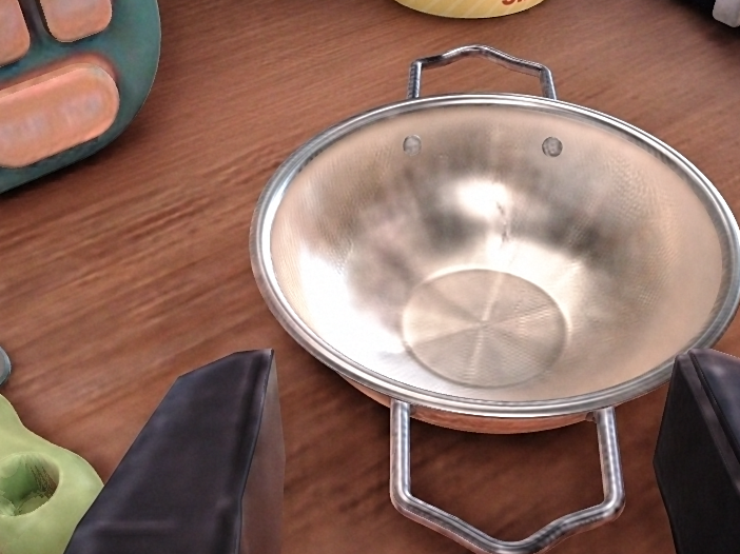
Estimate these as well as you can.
Q: Estimate how much forward motion is left before the fingertips draw level with the silver metal pan seen at column 413, row 234.
A. 433 millimetres B. 94 millimetres C. 44 millimetres D. 202 millimetres
A: B
Q: Estimate how much forward motion is left before the fingertips draw level with pixel column 527, row 192.
A. 10 millimetres B. 102 millimetres C. 48 millimetres D. 22 millimetres
A: B
Q: Estimate how much forward motion is left before the fingertips draw level with pixel column 398, row 270.
A. 48 millimetres B. 27 millimetres C. 85 millimetres
A: C
